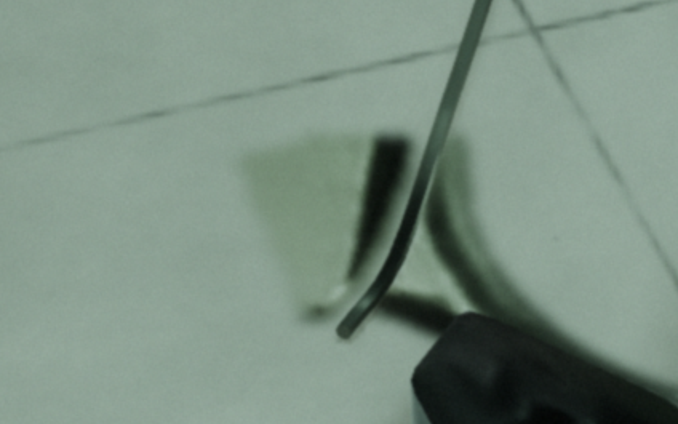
is pixel (x=517, y=343) further away than 0.8 m from cam
Yes.

Could you estimate how far pixel (x=456, y=335) is from the camera?
Roughly 1.9 m.

Please report the distance between the lens and pixel (x=453, y=343).
Roughly 1.9 m.

is pixel (x=597, y=405) further away than 4 m from cam
No.

What's the distance from my viewpoint to pixel (x=541, y=364)?
Roughly 1.9 m.

